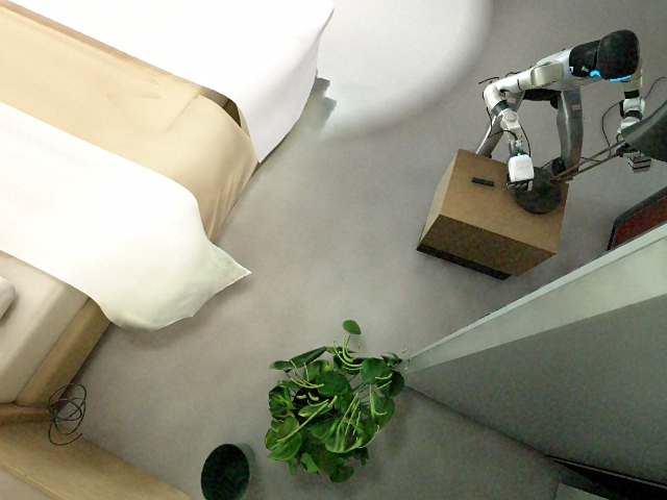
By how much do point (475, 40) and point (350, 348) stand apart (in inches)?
80.01

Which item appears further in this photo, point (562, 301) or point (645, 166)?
point (645, 166)

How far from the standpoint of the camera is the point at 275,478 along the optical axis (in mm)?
1706

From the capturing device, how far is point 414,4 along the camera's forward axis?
263.6 cm

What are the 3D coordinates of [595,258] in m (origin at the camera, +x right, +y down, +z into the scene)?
(0.309, 0.010, 0.488)

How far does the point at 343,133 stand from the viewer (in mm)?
2286

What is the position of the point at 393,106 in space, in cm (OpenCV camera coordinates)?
(34.2, -81.7, 236.1)

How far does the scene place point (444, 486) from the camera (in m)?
1.722

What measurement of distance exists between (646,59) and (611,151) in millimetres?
770

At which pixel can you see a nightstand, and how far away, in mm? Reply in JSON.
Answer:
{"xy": [480, 221], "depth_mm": 1624}

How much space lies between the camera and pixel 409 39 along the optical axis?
8.323 feet

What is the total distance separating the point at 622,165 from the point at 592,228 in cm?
46.2

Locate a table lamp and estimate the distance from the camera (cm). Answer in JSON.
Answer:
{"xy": [645, 131], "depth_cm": 105.1}

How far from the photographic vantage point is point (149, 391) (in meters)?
1.799

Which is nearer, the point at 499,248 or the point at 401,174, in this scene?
the point at 499,248

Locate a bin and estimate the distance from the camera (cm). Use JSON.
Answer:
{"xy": [218, 481], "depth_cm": 160.1}

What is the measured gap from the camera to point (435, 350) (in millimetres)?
1177

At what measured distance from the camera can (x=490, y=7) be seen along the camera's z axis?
2654mm

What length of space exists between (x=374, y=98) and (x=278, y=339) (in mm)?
1449

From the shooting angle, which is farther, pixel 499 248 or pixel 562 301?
pixel 499 248

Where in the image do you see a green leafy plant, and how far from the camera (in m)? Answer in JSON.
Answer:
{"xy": [339, 425], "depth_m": 1.343}
